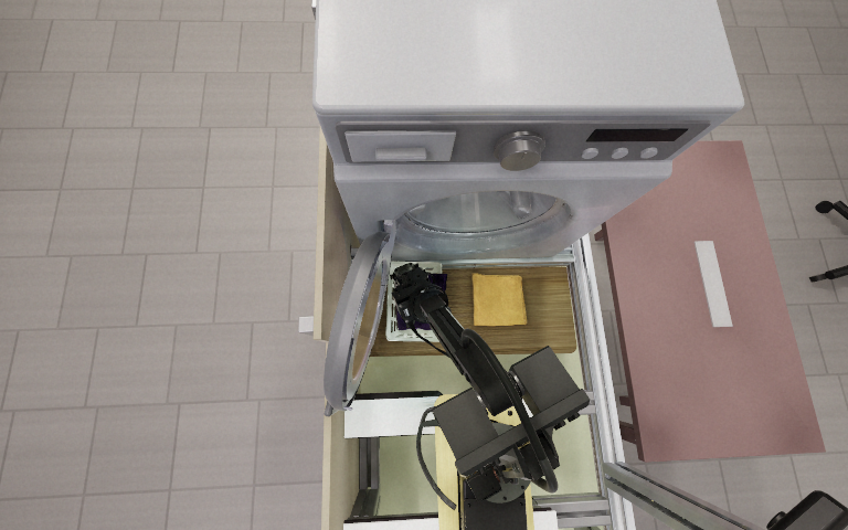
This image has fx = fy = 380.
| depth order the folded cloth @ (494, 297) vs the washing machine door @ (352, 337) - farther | The folded cloth. |
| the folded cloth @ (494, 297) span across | 10.2 centimetres. |
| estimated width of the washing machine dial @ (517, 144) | 4.8 centimetres. |
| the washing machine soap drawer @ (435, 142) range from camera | 34.9 centimetres. |
